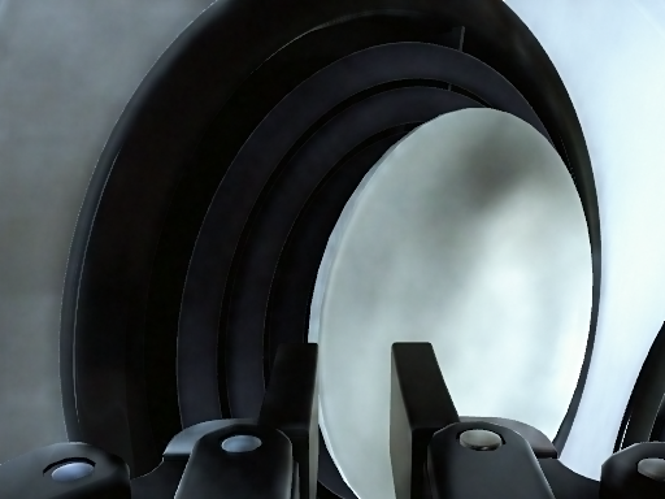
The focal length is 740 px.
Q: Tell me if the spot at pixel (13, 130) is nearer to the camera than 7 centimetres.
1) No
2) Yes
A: 1
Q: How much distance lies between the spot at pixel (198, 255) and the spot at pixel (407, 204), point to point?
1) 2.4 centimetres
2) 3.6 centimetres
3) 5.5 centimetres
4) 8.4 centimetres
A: 3
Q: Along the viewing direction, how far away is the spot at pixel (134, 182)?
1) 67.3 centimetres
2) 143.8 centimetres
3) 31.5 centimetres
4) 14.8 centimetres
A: 4
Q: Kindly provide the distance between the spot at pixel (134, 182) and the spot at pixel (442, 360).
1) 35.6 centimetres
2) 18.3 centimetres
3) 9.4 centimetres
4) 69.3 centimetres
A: 3
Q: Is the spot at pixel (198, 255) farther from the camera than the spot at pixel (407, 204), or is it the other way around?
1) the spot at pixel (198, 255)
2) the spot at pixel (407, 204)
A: 2
